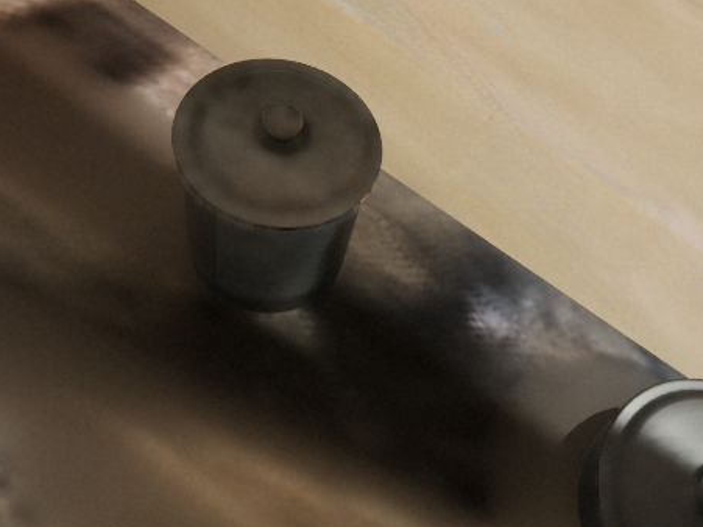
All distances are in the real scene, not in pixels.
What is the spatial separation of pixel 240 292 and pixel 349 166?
5.95 inches

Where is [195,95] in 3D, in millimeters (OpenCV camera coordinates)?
(-113, -121, 562)

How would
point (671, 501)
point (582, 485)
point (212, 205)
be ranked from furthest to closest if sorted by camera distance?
1. point (582, 485)
2. point (671, 501)
3. point (212, 205)

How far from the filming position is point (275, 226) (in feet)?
1.708

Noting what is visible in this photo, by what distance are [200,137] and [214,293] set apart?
6.44 inches

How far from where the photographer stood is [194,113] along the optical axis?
554 mm

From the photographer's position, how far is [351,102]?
0.584m

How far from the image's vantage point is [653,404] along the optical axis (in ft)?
2.002

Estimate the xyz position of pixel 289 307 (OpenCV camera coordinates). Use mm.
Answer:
(-54, 38, 652)

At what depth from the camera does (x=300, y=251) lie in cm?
56.8

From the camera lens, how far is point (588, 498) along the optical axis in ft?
1.957

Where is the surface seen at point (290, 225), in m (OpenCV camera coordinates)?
(-0.042, -0.026, 0.522)

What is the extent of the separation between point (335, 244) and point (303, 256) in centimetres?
3.1

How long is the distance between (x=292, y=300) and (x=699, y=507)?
1.202 ft

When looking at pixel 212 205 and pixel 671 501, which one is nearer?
pixel 212 205

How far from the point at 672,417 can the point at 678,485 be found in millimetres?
58

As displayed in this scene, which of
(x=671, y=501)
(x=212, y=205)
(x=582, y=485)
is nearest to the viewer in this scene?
(x=212, y=205)

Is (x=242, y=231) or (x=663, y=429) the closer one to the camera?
(x=242, y=231)

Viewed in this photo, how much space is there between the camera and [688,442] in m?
0.593

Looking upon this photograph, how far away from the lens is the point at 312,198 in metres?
0.531

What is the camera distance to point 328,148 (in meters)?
0.550

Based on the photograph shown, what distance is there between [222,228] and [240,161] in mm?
53
